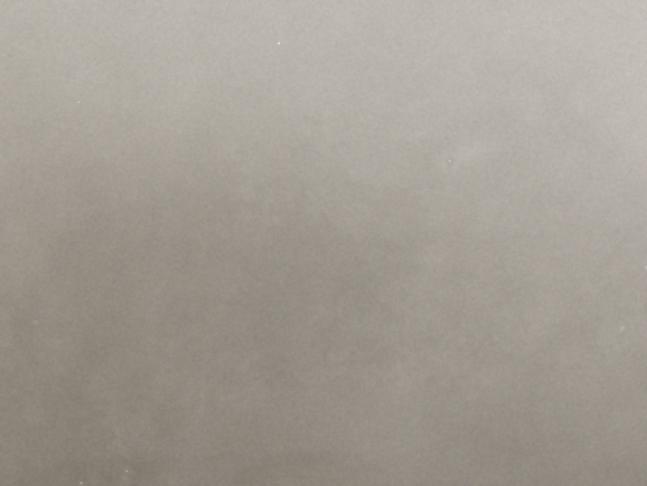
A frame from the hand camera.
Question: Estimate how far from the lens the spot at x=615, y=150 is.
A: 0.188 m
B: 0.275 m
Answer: B

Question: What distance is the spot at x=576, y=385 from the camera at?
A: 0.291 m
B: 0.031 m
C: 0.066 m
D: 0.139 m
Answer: A

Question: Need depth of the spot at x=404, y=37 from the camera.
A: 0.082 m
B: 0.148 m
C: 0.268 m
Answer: C

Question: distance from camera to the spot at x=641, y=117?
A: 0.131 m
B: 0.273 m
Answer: B

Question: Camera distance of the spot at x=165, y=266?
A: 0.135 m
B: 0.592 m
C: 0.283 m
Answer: C

